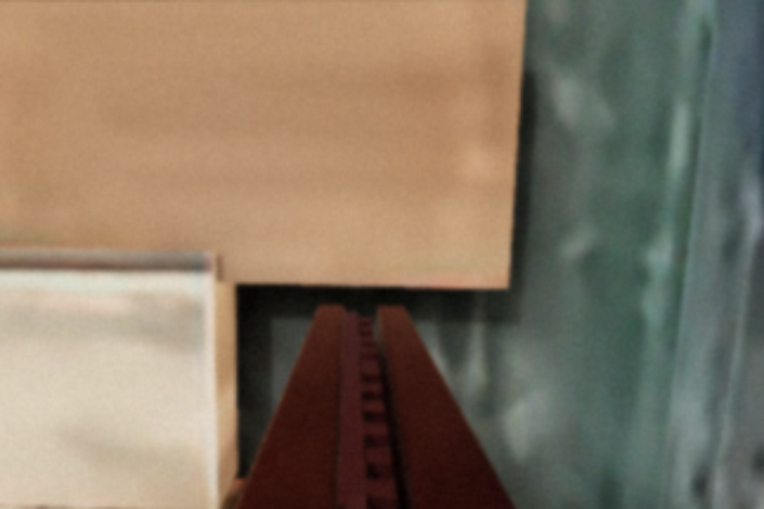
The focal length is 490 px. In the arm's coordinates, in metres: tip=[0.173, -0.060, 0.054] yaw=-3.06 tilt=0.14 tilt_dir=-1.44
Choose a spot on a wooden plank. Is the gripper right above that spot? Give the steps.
Wooden plank: at (8, 356)
Spot straight below the gripper: (357, 325)
Gap right in the picture ≈ -0.073 m
Gap up in the picture ≈ -0.005 m
Picture right, in the arm's axes = (cos(yaw), sin(yaw)) = (cos(-3.06), sin(-3.06)) = (-0.997, -0.082)
Picture up, in the arm's axes = (-sin(yaw), cos(yaw)) = (0.082, -0.997)
Move = gap right × picture right + gap up × picture up = -0.073 × (-0.997, -0.082) + (-0.005) × (0.082, -0.997) = (0.072, 0.011) m
Goal = tip + move = (0.173, -0.060) + (0.072, 0.011) = (0.245, -0.049) m
Length of the move = √(0.072² + 0.011²) = 0.073 m
Lined up (within 0.02 m)? 0.073 ≥ 0.02, so no
